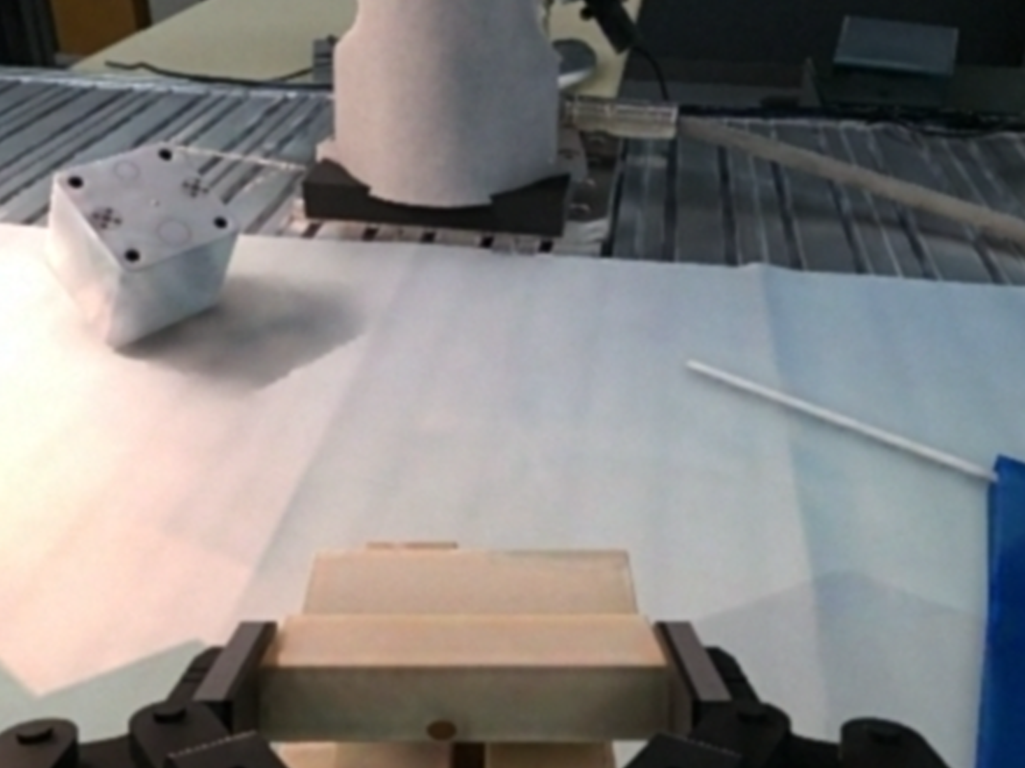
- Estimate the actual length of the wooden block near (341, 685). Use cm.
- 7 centimetres
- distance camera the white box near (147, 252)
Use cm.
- 50 centimetres
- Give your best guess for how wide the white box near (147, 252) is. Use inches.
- 4 inches
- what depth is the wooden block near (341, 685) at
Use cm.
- 18 centimetres
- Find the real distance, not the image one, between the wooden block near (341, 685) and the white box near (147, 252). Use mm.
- 364 millimetres
